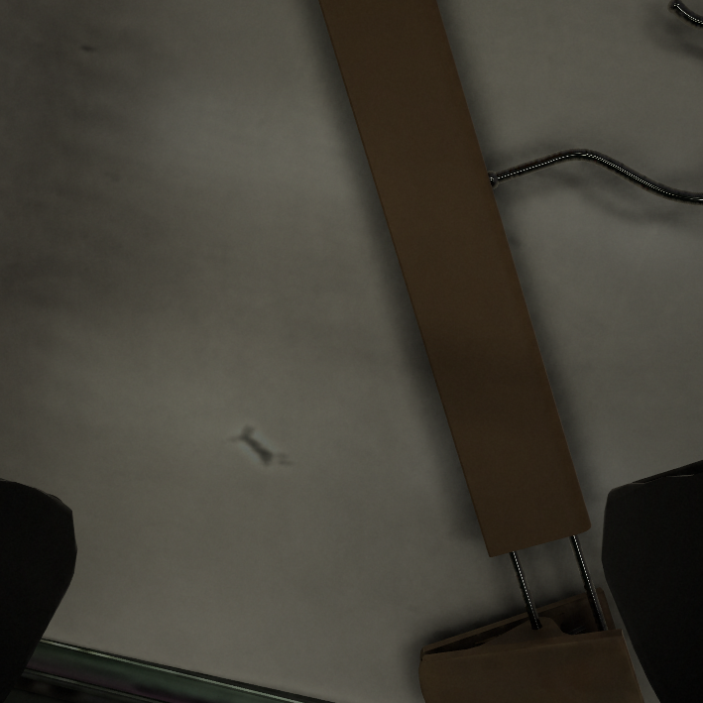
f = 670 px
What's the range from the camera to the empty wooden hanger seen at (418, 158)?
It's roughly 16.8 centimetres from the lens.
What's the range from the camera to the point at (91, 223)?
It's roughly 19.3 centimetres from the lens.
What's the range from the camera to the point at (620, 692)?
It's roughly 16.8 centimetres from the lens.
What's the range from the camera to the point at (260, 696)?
It's roughly 21.5 centimetres from the lens.
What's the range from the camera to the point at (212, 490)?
It's roughly 19.8 centimetres from the lens.
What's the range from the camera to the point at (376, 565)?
It's roughly 19.6 centimetres from the lens.
